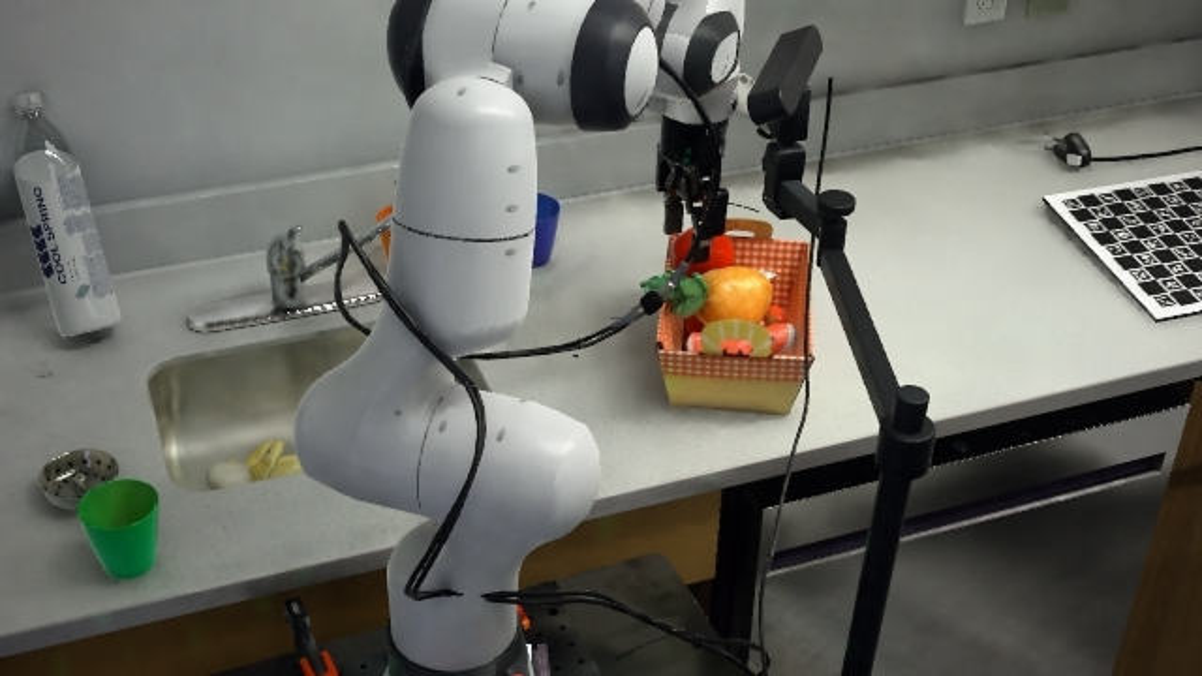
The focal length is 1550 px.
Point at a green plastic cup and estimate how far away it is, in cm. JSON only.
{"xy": [111, 507], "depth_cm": 158.8}
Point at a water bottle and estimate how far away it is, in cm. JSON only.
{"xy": [81, 246], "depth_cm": 187.2}
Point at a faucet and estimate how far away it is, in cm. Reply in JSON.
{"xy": [282, 258], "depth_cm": 191.9}
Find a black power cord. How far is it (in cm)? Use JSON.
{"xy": [1062, 151], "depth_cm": 234.9}
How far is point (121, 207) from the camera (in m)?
1.997
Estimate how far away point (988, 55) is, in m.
2.390
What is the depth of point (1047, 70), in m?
2.428
